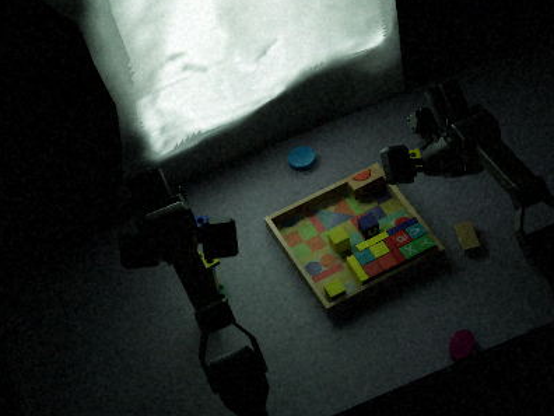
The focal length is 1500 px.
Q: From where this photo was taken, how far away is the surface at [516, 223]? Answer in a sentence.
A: The camera is separated from the surface at [516, 223] by 222 cm.
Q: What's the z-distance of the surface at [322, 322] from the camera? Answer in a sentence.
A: Along the camera's viewing axis, the surface at [322, 322] is 256 cm out.
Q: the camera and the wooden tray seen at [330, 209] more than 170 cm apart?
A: yes
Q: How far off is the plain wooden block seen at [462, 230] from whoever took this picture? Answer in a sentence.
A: The distance between the lens and the plain wooden block seen at [462, 230] is 263 cm.
